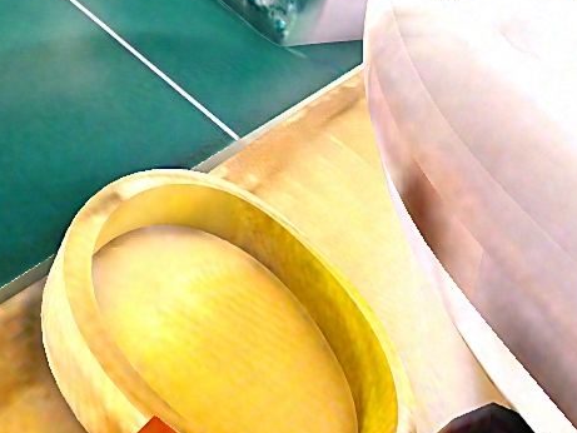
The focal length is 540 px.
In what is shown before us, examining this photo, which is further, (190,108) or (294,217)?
(190,108)

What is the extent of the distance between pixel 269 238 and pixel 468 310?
9.8cm

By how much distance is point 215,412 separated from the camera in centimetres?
11.5

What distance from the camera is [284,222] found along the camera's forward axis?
159mm

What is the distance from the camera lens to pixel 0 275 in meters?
0.113

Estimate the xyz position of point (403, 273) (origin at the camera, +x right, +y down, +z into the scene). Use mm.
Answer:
(42, 22, 209)

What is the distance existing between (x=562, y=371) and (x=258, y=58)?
0.280 metres

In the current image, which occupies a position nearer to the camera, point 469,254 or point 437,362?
point 469,254

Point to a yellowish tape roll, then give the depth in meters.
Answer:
[98,402], 0.087 meters

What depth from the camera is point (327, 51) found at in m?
0.403

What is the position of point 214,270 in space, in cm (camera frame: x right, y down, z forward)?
(-2.0, 1.5, 14.8)

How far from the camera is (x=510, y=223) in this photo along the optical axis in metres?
0.059

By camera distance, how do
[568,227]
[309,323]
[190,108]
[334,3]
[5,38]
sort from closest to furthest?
[568,227] → [309,323] → [5,38] → [190,108] → [334,3]

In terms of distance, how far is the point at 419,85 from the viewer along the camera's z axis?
75 millimetres

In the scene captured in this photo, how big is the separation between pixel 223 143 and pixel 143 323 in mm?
111

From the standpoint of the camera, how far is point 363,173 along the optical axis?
0.833ft

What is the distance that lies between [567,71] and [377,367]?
25.0cm

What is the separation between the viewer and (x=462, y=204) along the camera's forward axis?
63 millimetres
